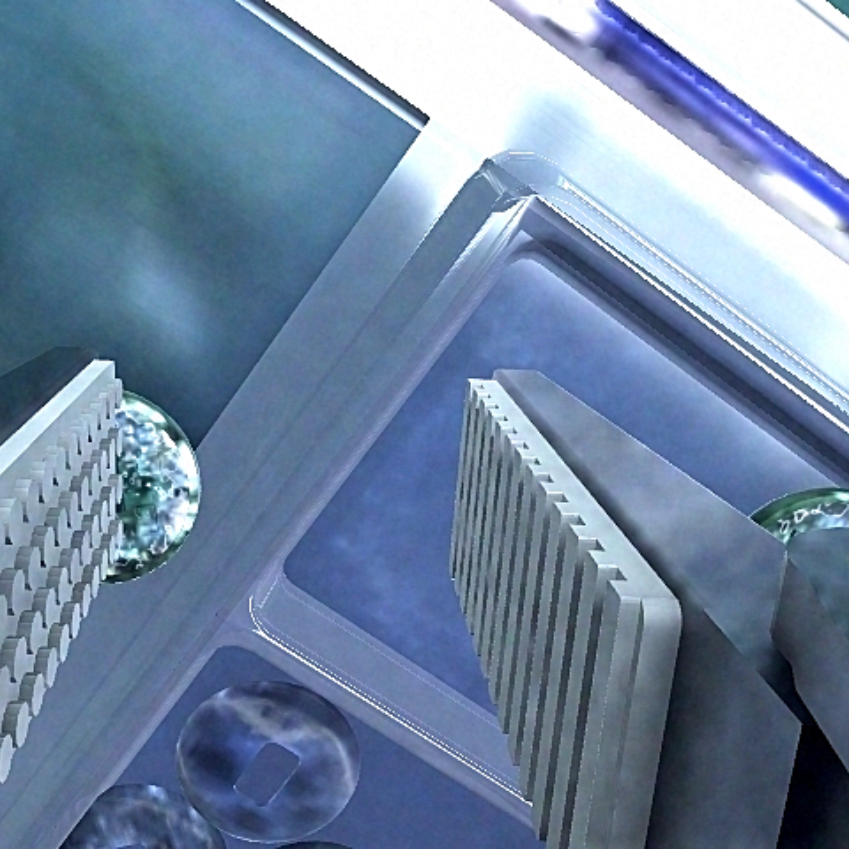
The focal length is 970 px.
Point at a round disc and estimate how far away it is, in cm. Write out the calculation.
Pixel: (202, 759)
Endpoints: (175, 762), (360, 762)
Apparent size = 360 - 175 = 185 px
True size ~ 2.8 cm
Distance = focal length * true size / apparent size = 970 * 2.8 / 185 = 14.7 cm
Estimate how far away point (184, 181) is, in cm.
12.8
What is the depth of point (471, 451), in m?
0.10
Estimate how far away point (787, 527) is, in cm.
13.2
